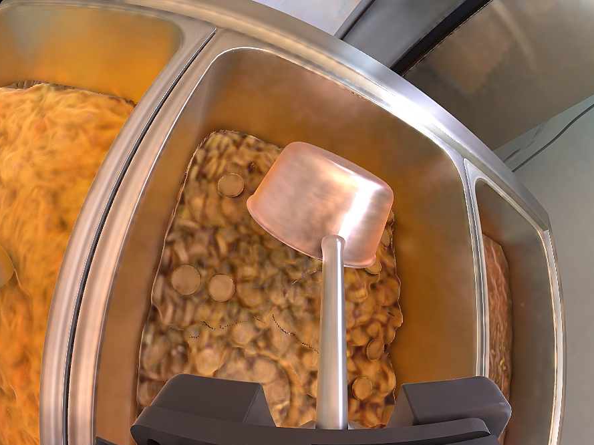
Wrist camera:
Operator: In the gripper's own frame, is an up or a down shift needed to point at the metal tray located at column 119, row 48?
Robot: Up.
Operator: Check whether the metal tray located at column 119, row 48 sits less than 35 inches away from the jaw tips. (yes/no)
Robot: Yes.
